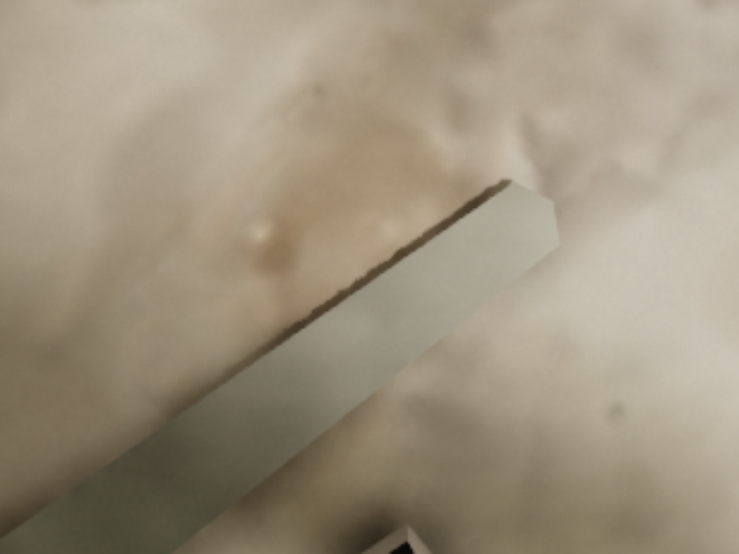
Q1. How far does the camera sit from the point at (x=226, y=452), in centimeters? Reply in plain English.
A1. It's roughly 16.0 cm from the lens.

Q2. How far is the point at (x=231, y=485) from where the picture was taken, in centimeters? Reply in plain English.
A2. I'd estimate 16.0 cm.

Q3. depth of the point at (x=298, y=406)
Answer in centimeters. Reply in plain English.
A3. The point at (x=298, y=406) sits about 15.9 cm away.

Q4. Range to the point at (x=442, y=257), in centimeters? Reply in plain English.
A4. Around 15.8 cm.

Q5. please estimate depth for the point at (x=284, y=437)
Answer in centimeters. Reply in plain English.
A5. 15.9 cm from the camera.

